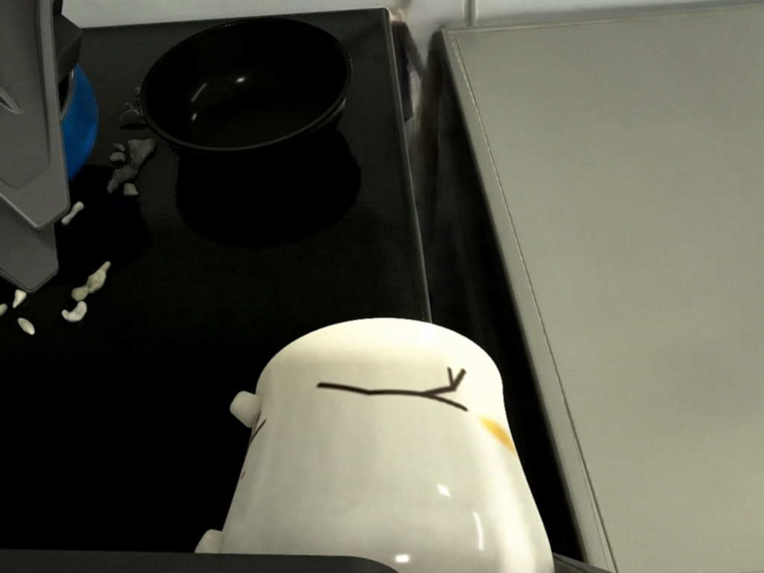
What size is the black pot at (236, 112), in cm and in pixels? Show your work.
Real size ≈ 15.9 cm
Edge pixels: (141, 114), (351, 84)
Apparent size = √((351 - 141)² + (114 - 84)²) = 212 px
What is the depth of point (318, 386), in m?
0.144
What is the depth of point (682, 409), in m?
0.390
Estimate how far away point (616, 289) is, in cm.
45.0
